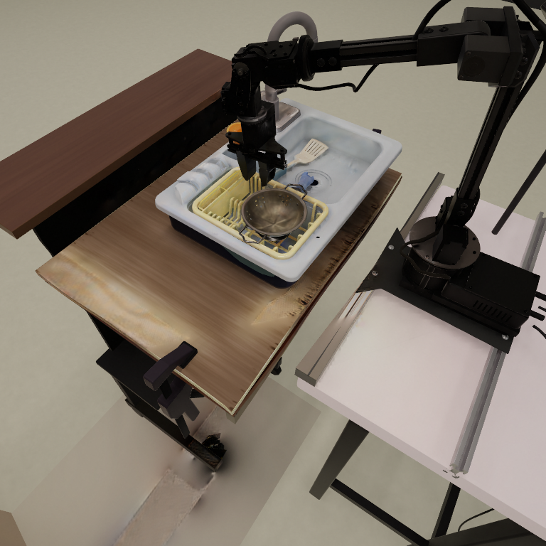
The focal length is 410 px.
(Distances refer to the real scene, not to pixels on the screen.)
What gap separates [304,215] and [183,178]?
0.664 feet

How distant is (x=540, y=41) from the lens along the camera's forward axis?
39.0cm

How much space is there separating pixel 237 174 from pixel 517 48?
1.402ft

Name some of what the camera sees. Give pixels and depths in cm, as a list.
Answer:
- spatula (311, 152): 82.2 cm
- metal colander (275, 225): 64.8 cm
- yellow dish rack (230, 189): 66.7 cm

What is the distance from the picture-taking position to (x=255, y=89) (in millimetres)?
516

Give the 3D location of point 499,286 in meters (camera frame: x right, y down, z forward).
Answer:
(0.341, 0.021, 0.618)

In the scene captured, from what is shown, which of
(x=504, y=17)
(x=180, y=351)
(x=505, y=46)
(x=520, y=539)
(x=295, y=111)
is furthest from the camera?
(x=295, y=111)

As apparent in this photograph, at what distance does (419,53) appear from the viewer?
0.422 meters

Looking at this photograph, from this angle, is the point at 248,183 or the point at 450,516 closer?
the point at 248,183

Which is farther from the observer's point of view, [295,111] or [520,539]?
[295,111]

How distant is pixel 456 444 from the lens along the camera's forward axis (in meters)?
0.552

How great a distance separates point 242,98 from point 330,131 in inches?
13.37

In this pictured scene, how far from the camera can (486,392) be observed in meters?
0.596

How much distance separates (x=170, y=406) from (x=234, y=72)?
0.457 meters

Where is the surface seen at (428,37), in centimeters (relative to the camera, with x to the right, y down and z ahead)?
(15.5, -23.5, 41.0)

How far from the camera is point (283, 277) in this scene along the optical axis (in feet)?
1.872

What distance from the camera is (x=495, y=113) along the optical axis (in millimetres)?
452

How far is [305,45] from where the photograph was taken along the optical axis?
0.451m
